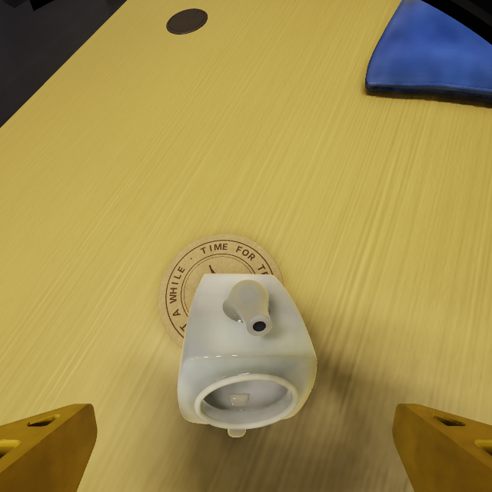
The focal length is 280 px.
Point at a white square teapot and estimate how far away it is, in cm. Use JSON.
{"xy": [250, 345], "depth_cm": 11.8}
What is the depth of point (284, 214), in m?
0.24
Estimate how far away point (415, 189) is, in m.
0.23
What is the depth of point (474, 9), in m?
0.01
